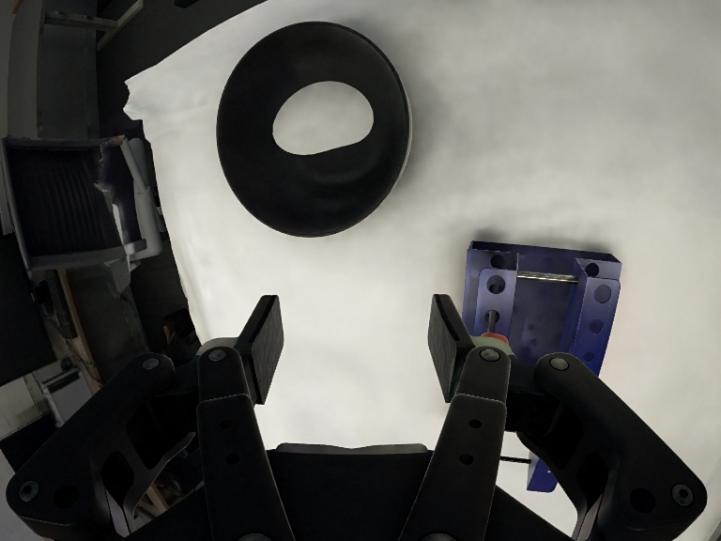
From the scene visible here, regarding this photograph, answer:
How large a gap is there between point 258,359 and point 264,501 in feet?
0.193

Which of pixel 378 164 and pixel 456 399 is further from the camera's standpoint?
pixel 378 164

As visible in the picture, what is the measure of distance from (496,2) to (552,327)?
27.9 cm

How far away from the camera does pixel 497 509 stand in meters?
0.048

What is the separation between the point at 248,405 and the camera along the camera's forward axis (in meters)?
0.066

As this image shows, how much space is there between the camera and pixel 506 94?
0.244 meters

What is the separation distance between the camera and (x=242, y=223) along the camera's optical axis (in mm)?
357

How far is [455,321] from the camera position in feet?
0.354

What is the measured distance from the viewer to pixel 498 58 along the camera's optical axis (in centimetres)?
23.8

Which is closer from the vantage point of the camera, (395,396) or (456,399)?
(456,399)

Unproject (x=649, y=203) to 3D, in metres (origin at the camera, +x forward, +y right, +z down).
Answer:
(0.219, 0.231, -0.054)

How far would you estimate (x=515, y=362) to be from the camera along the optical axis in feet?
0.303

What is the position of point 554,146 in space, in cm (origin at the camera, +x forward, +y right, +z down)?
(24.2, 15.2, -9.7)

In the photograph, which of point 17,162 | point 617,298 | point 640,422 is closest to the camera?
point 640,422

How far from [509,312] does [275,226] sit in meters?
0.189

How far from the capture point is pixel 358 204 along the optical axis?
29.7cm

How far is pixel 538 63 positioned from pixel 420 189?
14.7cm
